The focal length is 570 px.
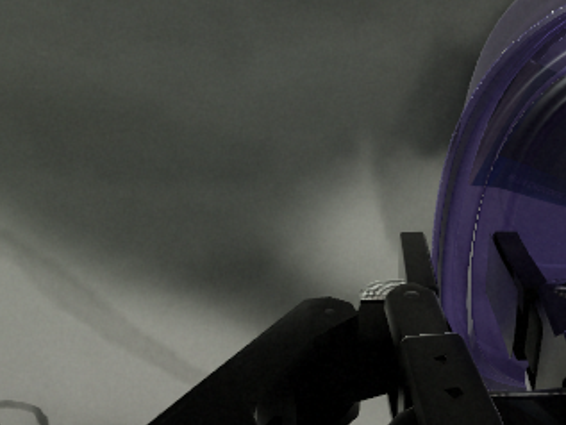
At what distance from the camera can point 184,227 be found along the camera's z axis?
25.4 cm

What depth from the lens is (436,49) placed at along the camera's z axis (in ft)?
0.635

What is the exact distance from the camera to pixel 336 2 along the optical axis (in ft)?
0.621

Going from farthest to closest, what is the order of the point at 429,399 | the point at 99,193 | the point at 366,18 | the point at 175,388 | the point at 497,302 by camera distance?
the point at 175,388, the point at 99,193, the point at 366,18, the point at 497,302, the point at 429,399

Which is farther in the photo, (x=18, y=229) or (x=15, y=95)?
(x=18, y=229)

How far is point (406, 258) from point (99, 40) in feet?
0.425

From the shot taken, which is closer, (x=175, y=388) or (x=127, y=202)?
(x=127, y=202)

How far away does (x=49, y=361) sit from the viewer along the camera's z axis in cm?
31.8

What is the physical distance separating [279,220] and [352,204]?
0.106 feet

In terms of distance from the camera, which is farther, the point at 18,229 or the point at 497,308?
the point at 18,229

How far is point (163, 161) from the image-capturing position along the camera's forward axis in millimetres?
234

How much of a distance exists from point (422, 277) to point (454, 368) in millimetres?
47

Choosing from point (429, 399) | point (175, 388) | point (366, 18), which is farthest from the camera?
point (175, 388)

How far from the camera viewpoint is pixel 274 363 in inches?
4.08

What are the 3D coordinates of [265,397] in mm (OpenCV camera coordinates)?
(-3, 32, 97)

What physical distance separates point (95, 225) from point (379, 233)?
0.120 meters

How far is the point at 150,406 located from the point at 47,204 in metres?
0.143

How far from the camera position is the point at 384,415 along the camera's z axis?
0.328m

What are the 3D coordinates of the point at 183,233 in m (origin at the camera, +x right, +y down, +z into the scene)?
(-0.041, 0.009, 0.256)

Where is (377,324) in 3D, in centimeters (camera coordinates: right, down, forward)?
(2.1, 2.5, 12.3)

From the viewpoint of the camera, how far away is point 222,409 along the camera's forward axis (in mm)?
93

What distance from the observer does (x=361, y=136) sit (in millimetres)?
217

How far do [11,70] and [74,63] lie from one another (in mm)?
22
